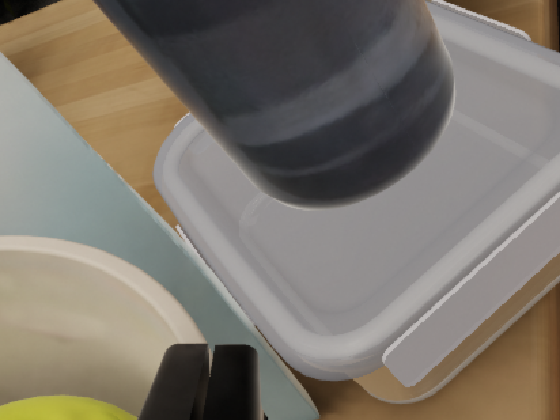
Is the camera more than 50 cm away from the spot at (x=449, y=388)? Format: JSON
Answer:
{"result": false}
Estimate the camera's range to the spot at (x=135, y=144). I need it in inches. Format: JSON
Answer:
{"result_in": 18}
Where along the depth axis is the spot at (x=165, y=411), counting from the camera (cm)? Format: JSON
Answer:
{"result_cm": 8}
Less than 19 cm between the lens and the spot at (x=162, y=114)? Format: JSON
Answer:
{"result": false}
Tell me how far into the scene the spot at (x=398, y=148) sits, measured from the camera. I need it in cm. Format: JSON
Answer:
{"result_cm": 23}
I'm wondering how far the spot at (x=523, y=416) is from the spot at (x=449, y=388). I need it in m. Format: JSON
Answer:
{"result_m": 0.03}
